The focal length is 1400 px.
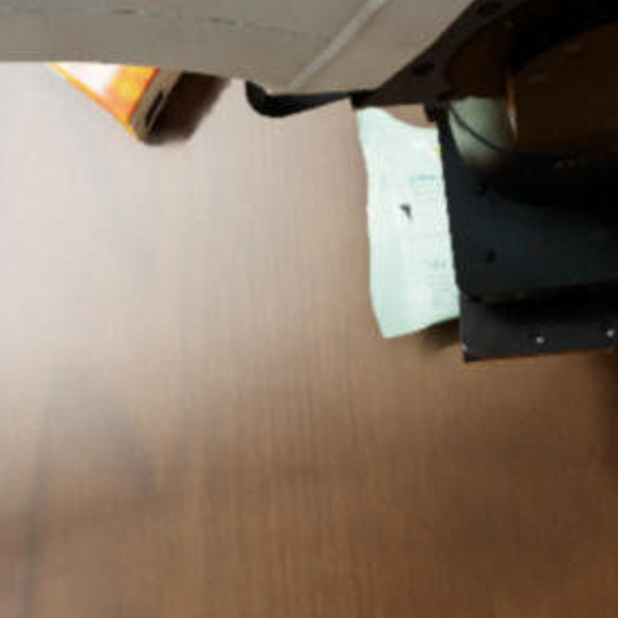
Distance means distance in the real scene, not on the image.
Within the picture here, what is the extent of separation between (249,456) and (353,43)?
32.0 cm

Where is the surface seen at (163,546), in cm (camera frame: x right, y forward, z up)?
(-5.4, 52.3, -8.8)

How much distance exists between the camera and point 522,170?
35.8 cm

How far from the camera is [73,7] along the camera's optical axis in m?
0.20

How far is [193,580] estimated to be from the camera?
51.9cm

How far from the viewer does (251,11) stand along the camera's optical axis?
8.28 inches

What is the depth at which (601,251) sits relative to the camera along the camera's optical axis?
0.39 m

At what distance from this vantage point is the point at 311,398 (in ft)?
1.71

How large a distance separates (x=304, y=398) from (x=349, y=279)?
4.8 cm

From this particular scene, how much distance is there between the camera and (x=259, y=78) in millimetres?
234

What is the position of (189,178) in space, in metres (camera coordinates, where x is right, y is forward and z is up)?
(-0.046, 0.543, 0.050)

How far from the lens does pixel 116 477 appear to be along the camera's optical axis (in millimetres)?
530

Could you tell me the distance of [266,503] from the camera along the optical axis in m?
0.52

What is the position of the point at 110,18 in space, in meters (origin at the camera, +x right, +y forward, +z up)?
(-0.029, 0.207, 0.043)
